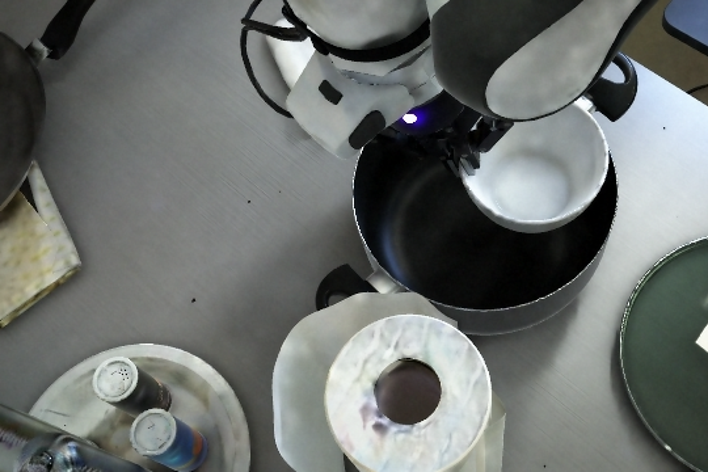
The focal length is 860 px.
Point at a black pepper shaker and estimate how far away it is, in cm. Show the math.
Location: (134, 386)
Endpoints: (119, 409), (145, 371)
Size in pixels = √((145 - 119)² + (409 - 371)²) = 46 px
Real size ≈ 3.9 cm
Distance = focal length × real size / size in pixels = 860 × 3.9 / 46 = 72.9 cm
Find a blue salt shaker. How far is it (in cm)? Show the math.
Location: (186, 455)
Endpoints: (157, 462), (179, 419)
Size in pixels = √((179 - 157)² + (462 - 419)²) = 48 px
Real size ≈ 4.2 cm
Distance = focal length × real size / size in pixels = 860 × 4.2 / 48 = 75.2 cm
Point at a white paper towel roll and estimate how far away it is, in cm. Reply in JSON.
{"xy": [416, 395], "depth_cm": 63.0}
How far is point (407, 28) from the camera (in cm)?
53.5
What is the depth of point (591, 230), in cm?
85.6
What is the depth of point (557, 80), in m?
0.451
